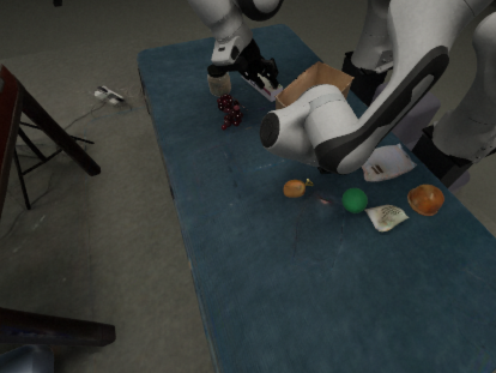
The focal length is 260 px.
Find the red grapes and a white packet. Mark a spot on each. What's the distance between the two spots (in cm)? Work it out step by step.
Red grapes: at (222, 101), depth ≈ 90.9 cm
White packet: at (387, 214), depth ≈ 67.7 cm
Offset in the image plane ≈ 59.1 cm
Depth offset = 90.9 - 67.7 = 23.2 cm
Distance = √(offset in the image plane² + depth offset²) = √(59.1² + 23.2²) = 63.5 cm
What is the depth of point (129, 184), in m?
1.58
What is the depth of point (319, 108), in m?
0.47
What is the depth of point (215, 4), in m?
0.57
